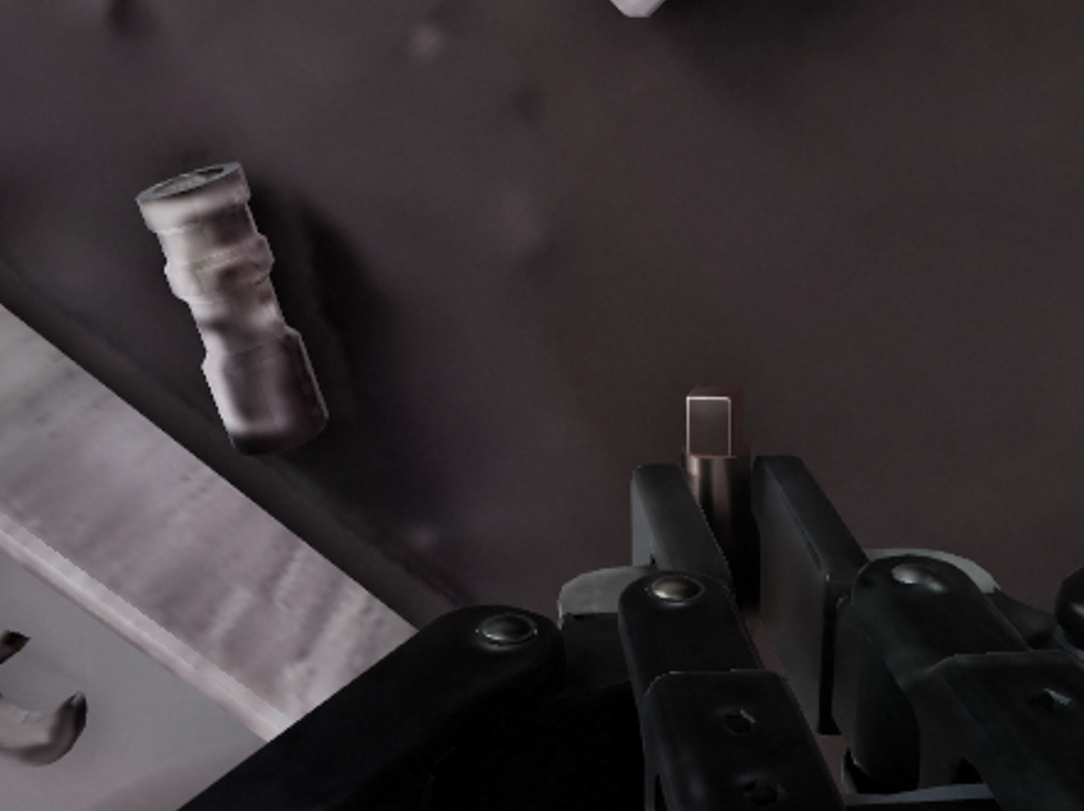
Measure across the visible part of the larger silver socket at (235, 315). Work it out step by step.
Physical size ≈ 4.7 cm
Edge pixels: (186, 174), (284, 452)
Apparent size = sqrt((284 - 186)^2 + (452 - 174)^2) = 295 px
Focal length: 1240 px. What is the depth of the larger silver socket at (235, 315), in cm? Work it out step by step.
Distance from the camera = focal length * physical size / apparent size = 1240 * 4.7 / 295 = 19.8 cm
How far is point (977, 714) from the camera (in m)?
0.097
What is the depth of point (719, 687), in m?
0.101
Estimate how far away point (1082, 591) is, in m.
0.119
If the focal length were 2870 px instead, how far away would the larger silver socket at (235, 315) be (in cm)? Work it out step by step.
Distance from the camera = focal length * physical size / apparent size = 2870 * 4.7 / 295 = 45.7 cm
